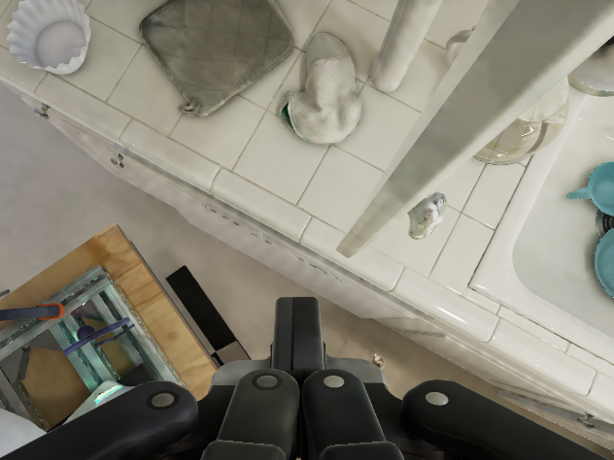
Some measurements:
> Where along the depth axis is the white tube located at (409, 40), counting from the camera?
71.8 centimeters
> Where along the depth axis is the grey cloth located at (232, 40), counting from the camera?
87.2 centimeters
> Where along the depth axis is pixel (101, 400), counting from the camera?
72.6 centimeters
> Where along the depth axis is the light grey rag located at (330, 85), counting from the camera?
83.8 centimeters
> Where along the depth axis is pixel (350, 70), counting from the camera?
86.9 centimeters
